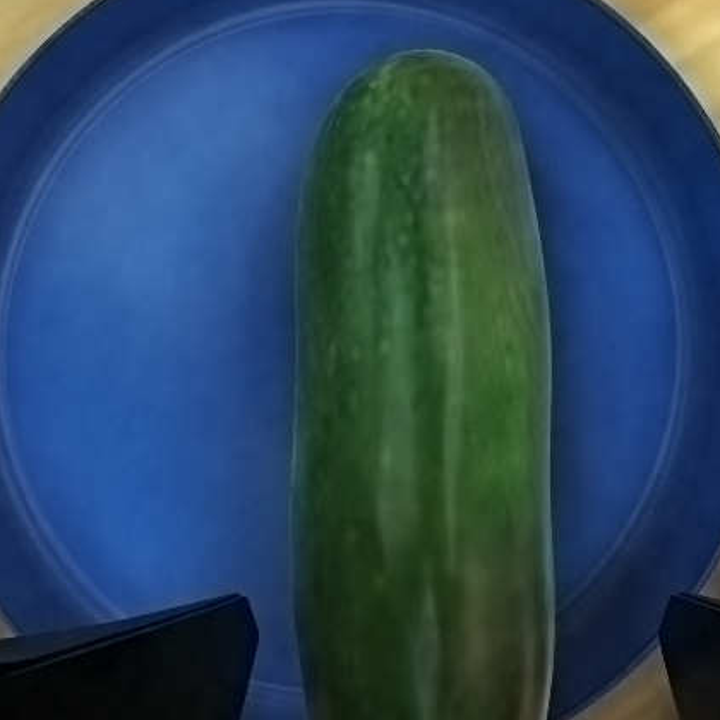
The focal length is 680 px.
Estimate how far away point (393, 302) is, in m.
0.10
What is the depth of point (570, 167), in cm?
13.5
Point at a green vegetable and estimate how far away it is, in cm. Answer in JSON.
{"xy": [379, 225], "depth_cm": 9.7}
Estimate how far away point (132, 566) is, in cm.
14.6
